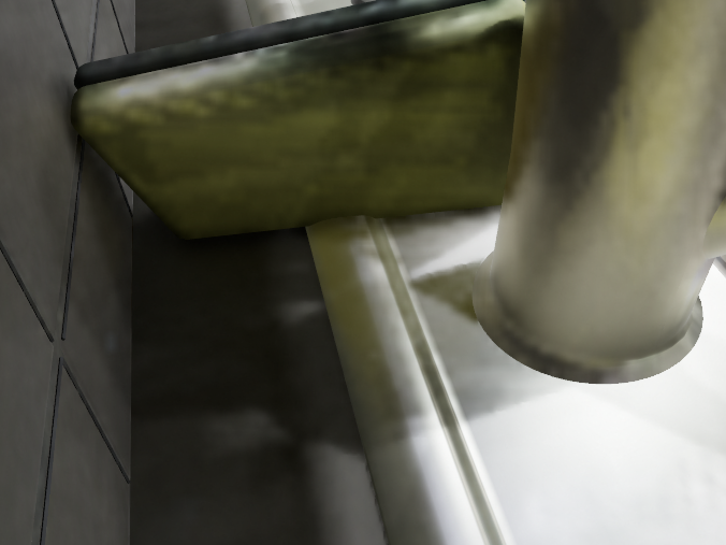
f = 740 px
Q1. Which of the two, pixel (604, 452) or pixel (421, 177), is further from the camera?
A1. pixel (421, 177)

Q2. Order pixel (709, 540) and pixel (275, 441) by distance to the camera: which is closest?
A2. pixel (709, 540)

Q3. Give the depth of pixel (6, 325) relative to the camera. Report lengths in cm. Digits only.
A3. 11.0

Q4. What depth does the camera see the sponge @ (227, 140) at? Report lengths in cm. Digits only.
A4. 18.2

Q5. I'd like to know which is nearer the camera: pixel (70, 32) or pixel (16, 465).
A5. pixel (16, 465)

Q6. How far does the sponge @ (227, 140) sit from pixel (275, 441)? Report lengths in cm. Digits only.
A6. 7.5

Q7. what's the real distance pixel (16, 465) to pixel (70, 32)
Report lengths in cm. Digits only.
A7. 13.7

